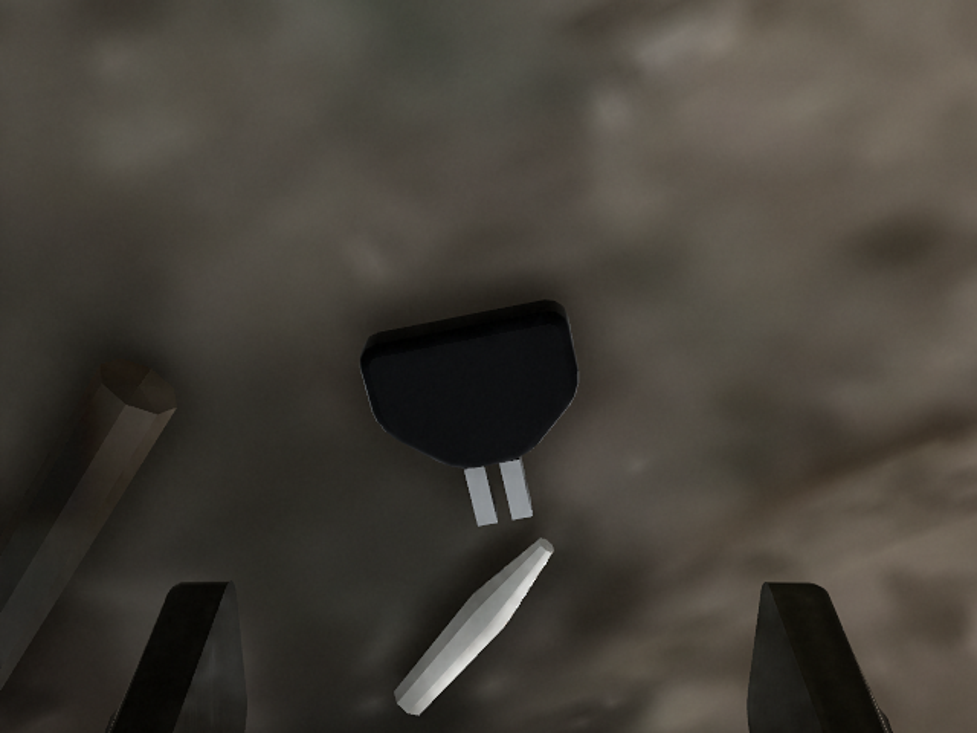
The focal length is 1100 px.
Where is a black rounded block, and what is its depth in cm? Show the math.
Pixel: (443, 405)
Edge pixels: (391, 436), (572, 401)
Apparent size = √((572 − 391)² + (436 − 401)²) = 184 px
Physical size ≈ 3.5 cm
Depth = focal length × physical size / apparent size = 1100 × 3.5 / 184 = 20.9 cm
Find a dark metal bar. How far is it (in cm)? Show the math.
Pixel: (99, 420)
Edge pixels: (23, 496), (93, 540)
Apparent size = √((93 − 23)² + (540 − 496)²) = 83 px
Physical size ≈ 1.6 cm
Depth = focal length × physical size / apparent size = 1100 × 1.6 / 83 = 21.2 cm
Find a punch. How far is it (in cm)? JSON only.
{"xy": [435, 665], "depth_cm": 23.2}
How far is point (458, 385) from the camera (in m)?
0.205
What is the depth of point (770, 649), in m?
0.125
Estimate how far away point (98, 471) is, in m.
0.206
